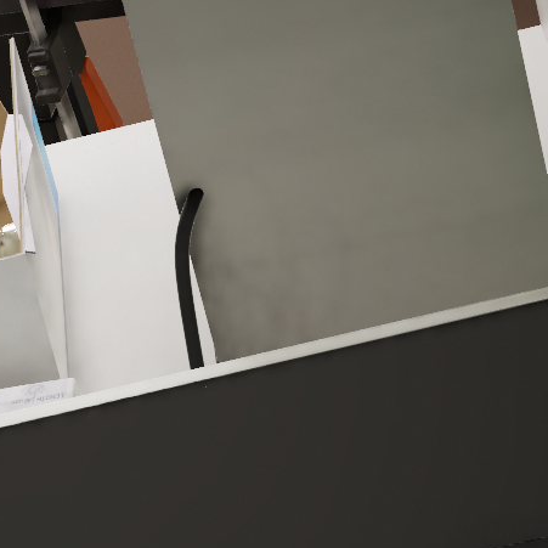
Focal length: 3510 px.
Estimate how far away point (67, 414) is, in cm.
195.5
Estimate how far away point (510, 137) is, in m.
2.048
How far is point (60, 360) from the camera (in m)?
2.249
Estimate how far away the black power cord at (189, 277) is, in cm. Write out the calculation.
True size ≈ 10.0 cm
Opposite edges: (189, 193), (189, 363)
Apparent size = 363 - 193 = 170 px
Distance from the camera = focal length × true size / apparent size = 3510 × 10.0 / 170 = 206.5 cm
